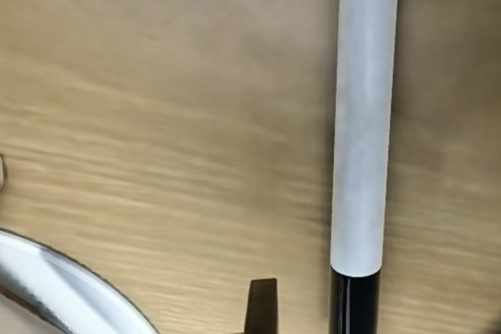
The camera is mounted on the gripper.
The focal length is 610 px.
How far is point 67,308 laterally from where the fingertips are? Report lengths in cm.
Probably 11.1 cm left.
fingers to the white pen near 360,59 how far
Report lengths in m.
About 0.068 m straight-line.
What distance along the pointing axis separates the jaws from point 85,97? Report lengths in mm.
43 mm in the pointing direction.
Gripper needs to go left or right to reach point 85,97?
Left, that's it.
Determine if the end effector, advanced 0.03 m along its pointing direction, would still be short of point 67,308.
yep
